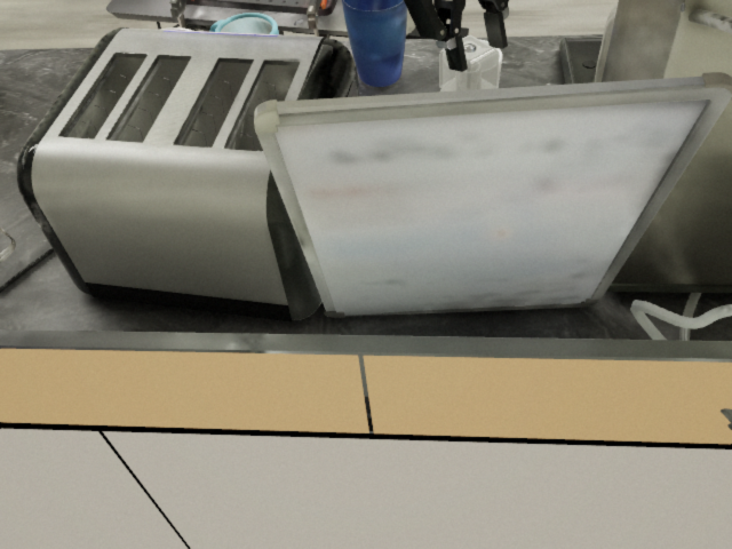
Operator: How far does the camera sit from point (358, 45)? (Unit: inches)
Robot: 36.6
Operator: The whiteboard near (411, 196) is how far from the camera? (Unit: inches)
Robot: 19.8
Operator: Given 10 inches, is point (178, 245) nearer the camera than that?
Robot: no
Operator: In this picture, how far from the camera is point (198, 336)? (Unit: inches)
Robot: 24.0
Operator: Any idea how far the whiteboard near (411, 196) is from point (204, 228)? (Unit: inches)
Robot: 8.9
Operator: What's the as-the-crow-flies distance from point (358, 45) to point (178, 245)? (Unit: inches)
Robot: 16.0
Operator: how far between point (111, 246) and point (198, 336)
(Unit: inches)
Robot: 6.1
Operator: Estimate how far from the lens point (204, 228) is. (Unit: inches)
Robot: 25.4
